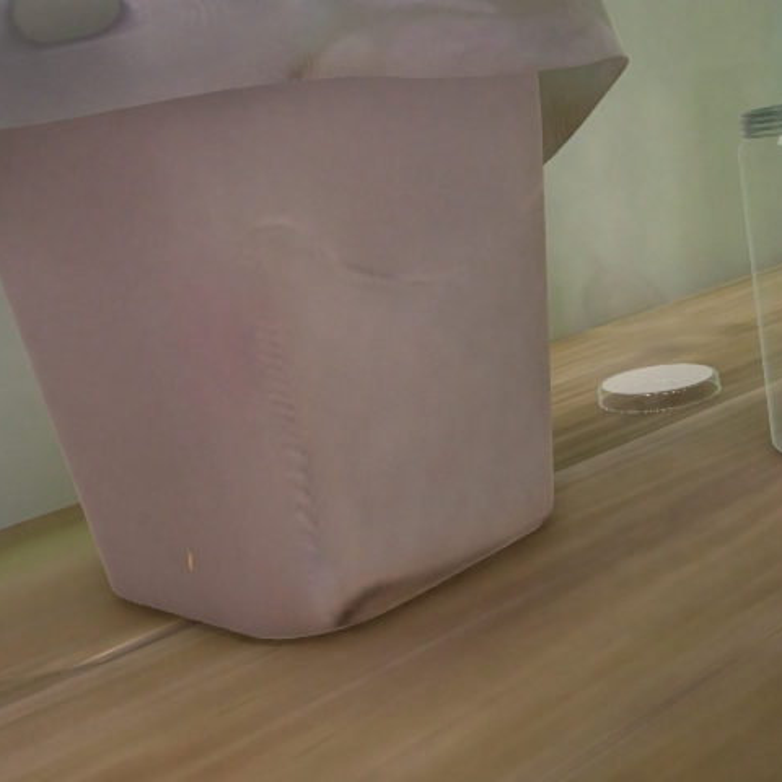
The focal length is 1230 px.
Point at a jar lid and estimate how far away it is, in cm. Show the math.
Pixel: (637, 396)
Opposite edges: (597, 397), (719, 379)
Span in the image = √((719 − 597)² + (397 − 379)²) = 123 px
Physical span ≈ 6.9 cm
Distance = focal length × physical span ÷ span in the image = 1230 × 6.9 ÷ 123 = 69.0 cm
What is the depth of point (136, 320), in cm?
45.5
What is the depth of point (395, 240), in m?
0.461
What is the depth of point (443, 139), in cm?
47.2
